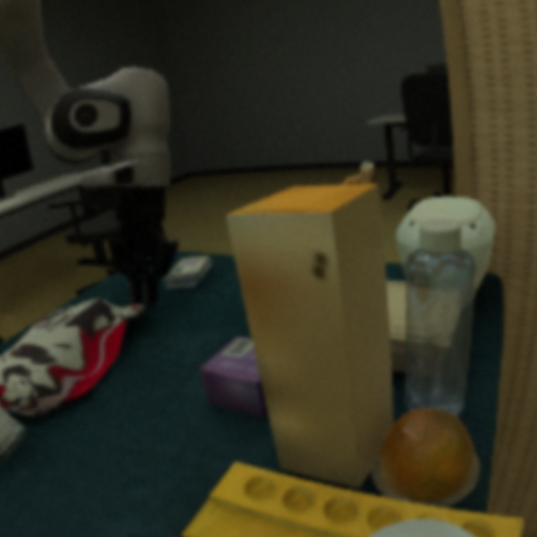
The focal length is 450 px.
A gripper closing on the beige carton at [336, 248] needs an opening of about 99 millimetres.
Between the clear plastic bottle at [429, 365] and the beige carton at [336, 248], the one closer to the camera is the beige carton.
